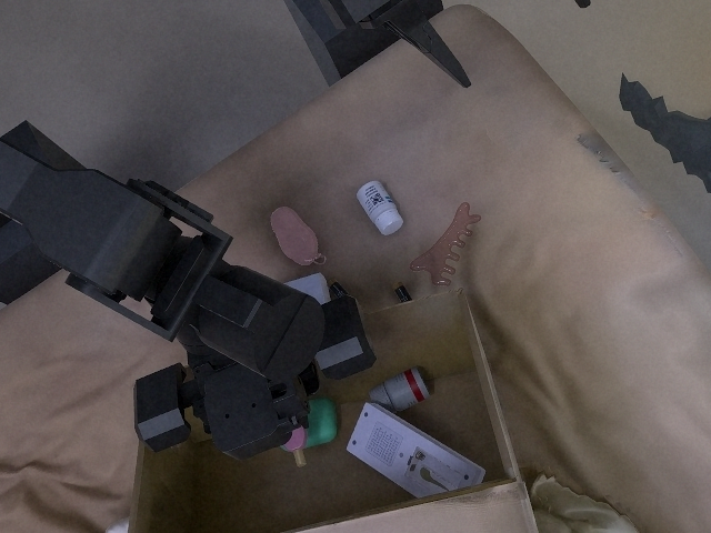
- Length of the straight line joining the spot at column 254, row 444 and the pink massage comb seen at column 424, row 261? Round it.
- ~29 centimetres.
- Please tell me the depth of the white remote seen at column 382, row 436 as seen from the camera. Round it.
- ~74 centimetres.
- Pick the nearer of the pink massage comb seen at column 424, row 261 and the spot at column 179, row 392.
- The spot at column 179, row 392.
